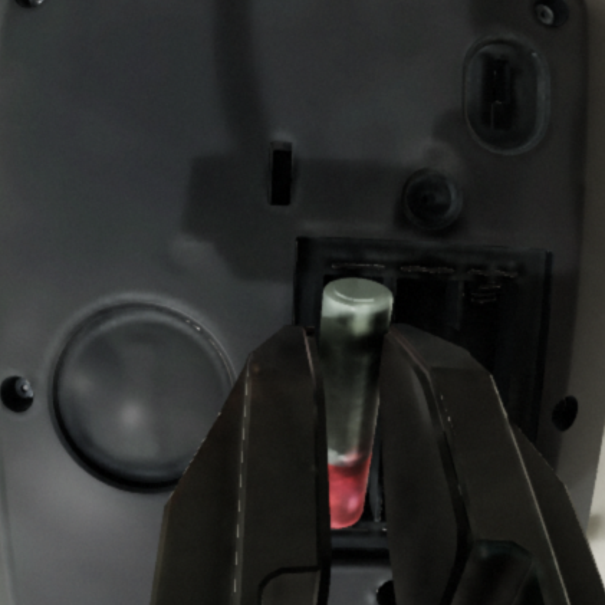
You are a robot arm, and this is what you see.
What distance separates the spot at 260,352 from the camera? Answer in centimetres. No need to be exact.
9 cm
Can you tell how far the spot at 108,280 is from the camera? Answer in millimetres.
116 mm
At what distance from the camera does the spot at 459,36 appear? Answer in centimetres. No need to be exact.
11 cm
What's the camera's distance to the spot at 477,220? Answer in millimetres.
116 mm
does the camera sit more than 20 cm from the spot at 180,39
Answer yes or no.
no
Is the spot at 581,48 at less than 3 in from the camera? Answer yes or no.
no
